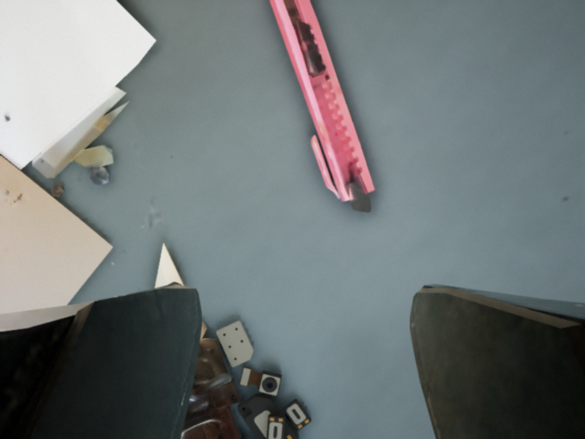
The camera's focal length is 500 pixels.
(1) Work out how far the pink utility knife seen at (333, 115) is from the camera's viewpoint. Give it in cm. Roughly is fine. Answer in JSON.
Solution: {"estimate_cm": 22}
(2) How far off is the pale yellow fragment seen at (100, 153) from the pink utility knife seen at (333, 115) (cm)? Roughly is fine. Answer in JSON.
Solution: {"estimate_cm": 11}
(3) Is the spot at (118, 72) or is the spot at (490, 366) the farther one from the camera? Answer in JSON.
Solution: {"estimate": "spot at (118, 72)"}
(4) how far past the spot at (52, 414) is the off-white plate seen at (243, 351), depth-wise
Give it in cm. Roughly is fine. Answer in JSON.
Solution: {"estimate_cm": 18}
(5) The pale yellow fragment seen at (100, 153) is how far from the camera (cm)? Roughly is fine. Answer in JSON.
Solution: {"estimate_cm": 23}
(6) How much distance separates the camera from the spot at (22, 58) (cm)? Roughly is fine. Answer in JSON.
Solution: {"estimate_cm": 23}
